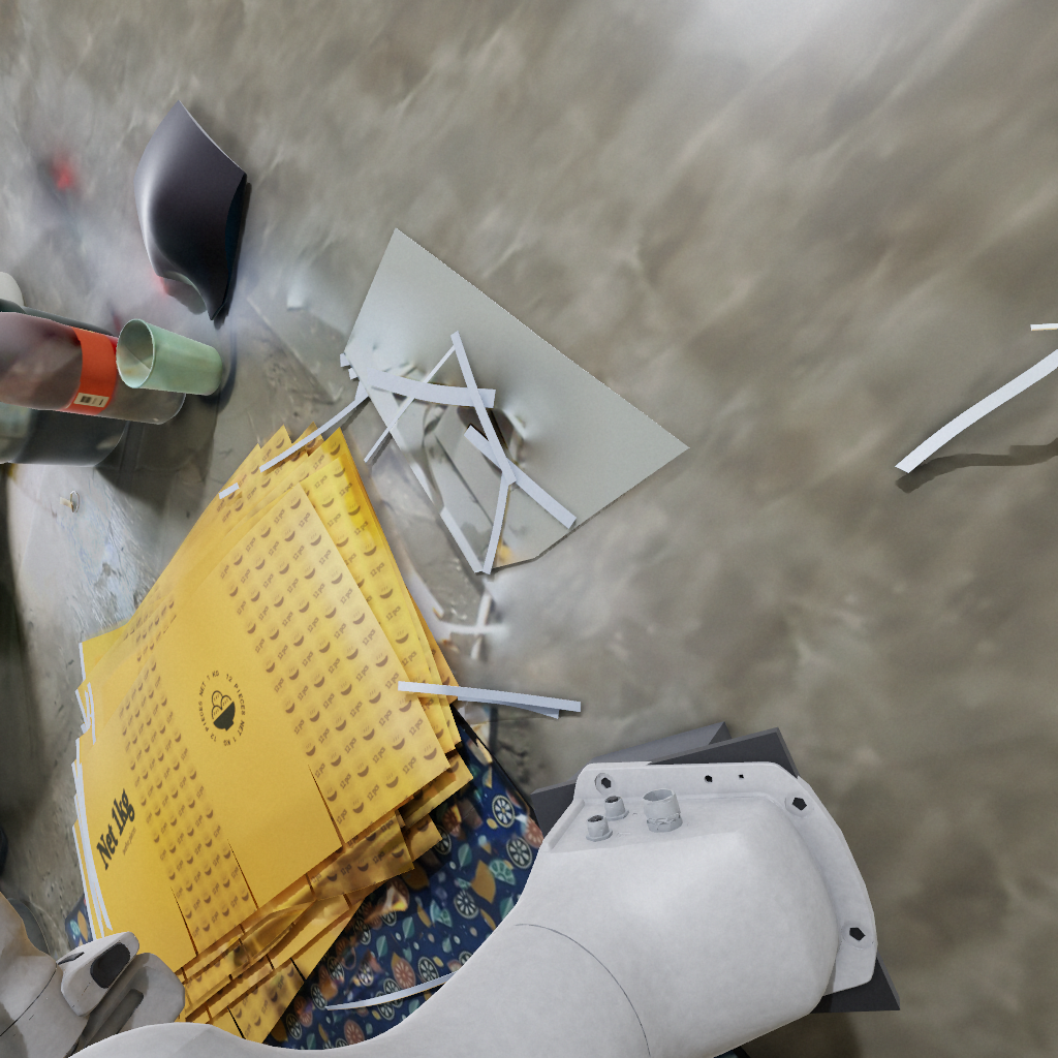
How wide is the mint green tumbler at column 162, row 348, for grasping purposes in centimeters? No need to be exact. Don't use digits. Eight centimetres.
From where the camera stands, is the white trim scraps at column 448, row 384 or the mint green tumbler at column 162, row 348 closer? The white trim scraps.
